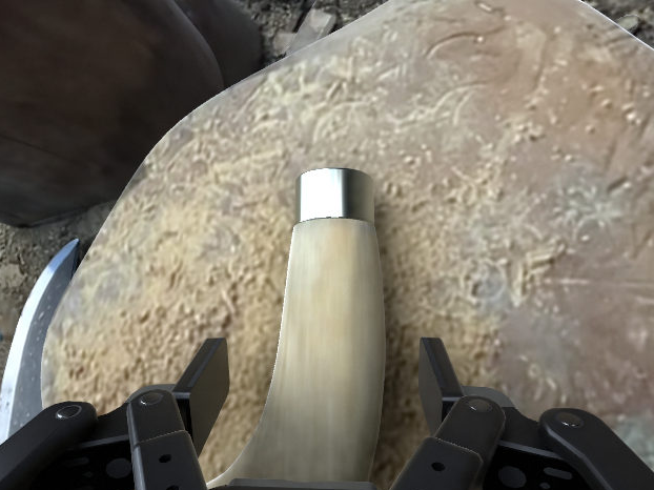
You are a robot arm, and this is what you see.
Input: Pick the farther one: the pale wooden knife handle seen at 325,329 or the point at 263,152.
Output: The point at 263,152.
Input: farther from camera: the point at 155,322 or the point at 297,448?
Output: The point at 155,322.
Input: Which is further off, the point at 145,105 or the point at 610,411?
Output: The point at 145,105.
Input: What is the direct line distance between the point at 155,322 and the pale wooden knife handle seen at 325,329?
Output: About 8.2 cm.
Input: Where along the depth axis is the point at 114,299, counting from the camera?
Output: About 18.9 cm.
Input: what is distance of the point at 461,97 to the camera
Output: About 19.0 cm.
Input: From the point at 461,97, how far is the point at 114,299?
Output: About 17.2 cm.
